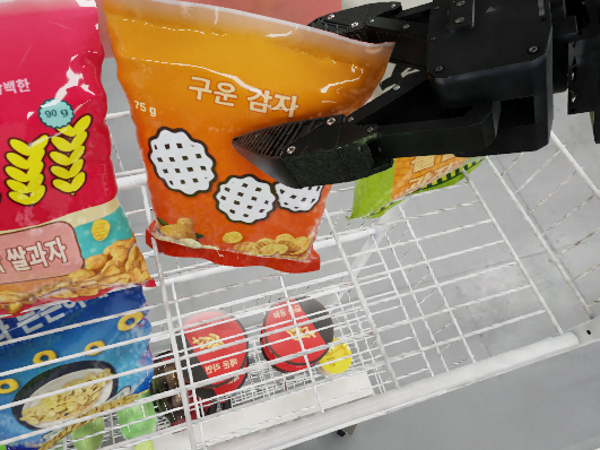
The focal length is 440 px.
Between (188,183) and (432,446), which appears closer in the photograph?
(188,183)

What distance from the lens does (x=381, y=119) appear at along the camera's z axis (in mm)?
221

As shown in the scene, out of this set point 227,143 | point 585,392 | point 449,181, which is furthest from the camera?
point 585,392

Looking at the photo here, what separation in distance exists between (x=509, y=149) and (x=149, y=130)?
20.9cm

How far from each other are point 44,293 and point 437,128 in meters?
0.300

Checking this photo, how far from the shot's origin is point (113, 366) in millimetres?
489

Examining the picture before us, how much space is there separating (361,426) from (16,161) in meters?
1.156

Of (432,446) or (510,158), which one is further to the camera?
(510,158)

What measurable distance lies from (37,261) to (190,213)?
0.352ft

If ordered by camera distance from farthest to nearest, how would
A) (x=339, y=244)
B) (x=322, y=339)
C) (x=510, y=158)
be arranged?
1. (x=510, y=158)
2. (x=322, y=339)
3. (x=339, y=244)

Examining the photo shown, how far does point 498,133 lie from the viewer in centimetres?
20.8

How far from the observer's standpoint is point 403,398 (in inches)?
14.10

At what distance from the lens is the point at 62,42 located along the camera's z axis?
0.811 feet

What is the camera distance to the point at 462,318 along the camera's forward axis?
54.78 inches

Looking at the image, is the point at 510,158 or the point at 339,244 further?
the point at 510,158

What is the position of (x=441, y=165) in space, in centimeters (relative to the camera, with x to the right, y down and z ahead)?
(12.7, -5.4, 40.5)

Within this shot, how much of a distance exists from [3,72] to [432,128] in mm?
237

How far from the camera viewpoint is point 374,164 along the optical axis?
22.6 cm

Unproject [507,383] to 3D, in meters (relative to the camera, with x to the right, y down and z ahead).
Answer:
(0.592, 0.452, 1.319)

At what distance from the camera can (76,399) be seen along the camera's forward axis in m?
0.472

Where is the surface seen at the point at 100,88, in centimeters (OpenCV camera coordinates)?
(-12.4, -8.4, 26.3)

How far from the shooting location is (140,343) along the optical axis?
0.512 metres

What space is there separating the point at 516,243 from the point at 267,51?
1.509 metres
